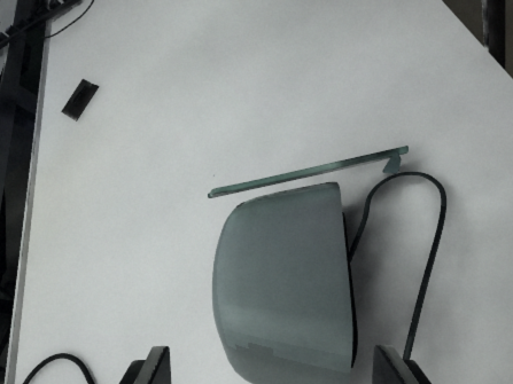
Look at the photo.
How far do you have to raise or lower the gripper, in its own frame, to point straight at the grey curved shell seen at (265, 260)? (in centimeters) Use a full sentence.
In the tool frame, the vertical correction needed to align with the grey curved shell seen at (265, 260) is 1.1 cm up.
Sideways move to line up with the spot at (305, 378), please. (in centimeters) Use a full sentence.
The lateral offset of the spot at (305, 378) from the gripper fingertips is 2.5 cm to the right.
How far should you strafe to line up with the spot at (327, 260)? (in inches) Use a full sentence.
The lateral move that lines the hand up with the spot at (327, 260) is 1.7 in to the right.
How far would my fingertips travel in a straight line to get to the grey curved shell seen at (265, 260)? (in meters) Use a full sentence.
The Euclidean distance from the gripper fingertips to the grey curved shell seen at (265, 260) is 0.095 m.
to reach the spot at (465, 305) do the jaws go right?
Yes
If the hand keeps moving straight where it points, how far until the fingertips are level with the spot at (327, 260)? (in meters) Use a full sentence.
The fingertips would draw level with the spot at (327, 260) after a forward move of 0.096 m.
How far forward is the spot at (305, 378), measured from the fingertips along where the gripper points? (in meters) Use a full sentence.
The approach depth from the fingertips to the spot at (305, 378) is about 0.067 m.
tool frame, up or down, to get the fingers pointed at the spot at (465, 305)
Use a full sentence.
To aim directly at the spot at (465, 305), the end effector must shift, in its own frame, down.
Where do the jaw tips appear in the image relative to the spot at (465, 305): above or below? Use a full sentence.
In the image, the jaw tips are below the spot at (465, 305).
